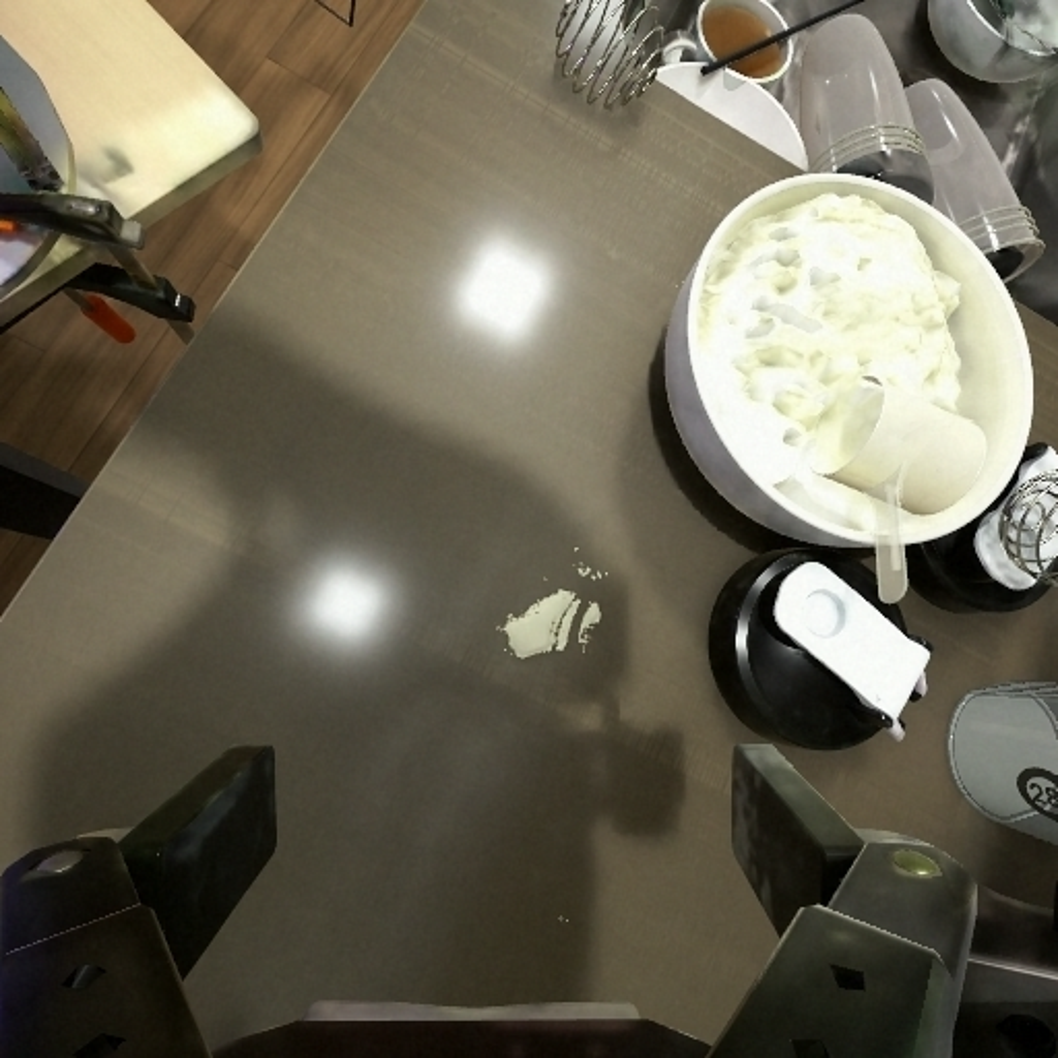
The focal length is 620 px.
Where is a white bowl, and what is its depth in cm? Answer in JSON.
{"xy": [1001, 331], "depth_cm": 28.4}
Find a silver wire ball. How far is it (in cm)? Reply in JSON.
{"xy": [1001, 525], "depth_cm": 27.8}
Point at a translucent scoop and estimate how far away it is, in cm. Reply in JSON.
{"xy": [906, 451], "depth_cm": 24.5}
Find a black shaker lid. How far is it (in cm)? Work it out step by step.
Position in the image: (839, 691)
Opposite edges: (821, 548), (821, 750)
Span in pixels = 750 - 548 = 202 px
True span: about 9.2 cm
Depth = focal length * true span / span in pixels = 620 * 9.2 / 202 = 28.2 cm
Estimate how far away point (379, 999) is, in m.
0.251
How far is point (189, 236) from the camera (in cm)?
121.8
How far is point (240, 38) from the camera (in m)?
1.305
